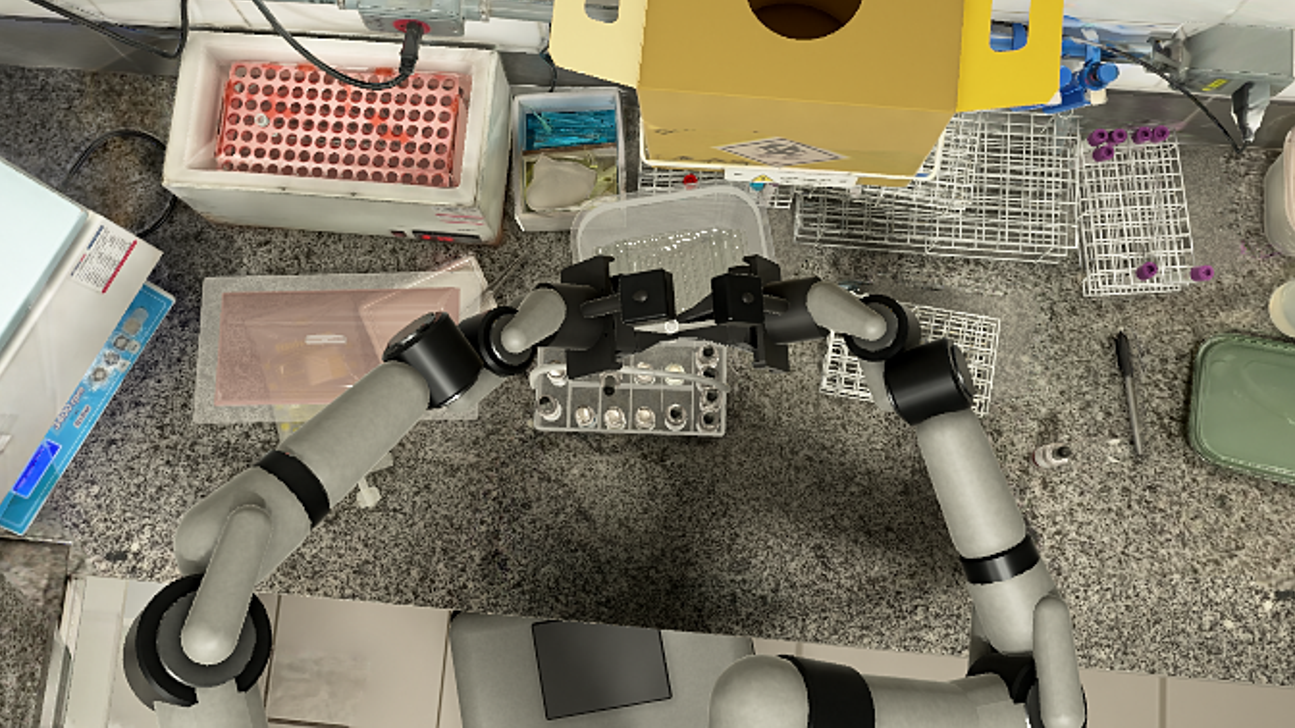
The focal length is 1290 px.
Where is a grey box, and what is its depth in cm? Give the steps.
Position in the image: (1184, 60)
Edge pixels: (1152, 55), (1292, 64)
Apparent span = sqrt((1292 - 1152)^2 + (64 - 55)^2) = 140 px
Actual span ≈ 11.9 cm
Depth = focal length * actual span / apparent span = 1290 * 11.9 / 140 = 109.7 cm
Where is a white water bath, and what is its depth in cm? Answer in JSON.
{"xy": [195, 170], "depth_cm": 134.0}
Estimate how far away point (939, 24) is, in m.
0.90
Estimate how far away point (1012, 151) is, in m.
1.47
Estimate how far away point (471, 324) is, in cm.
105.9
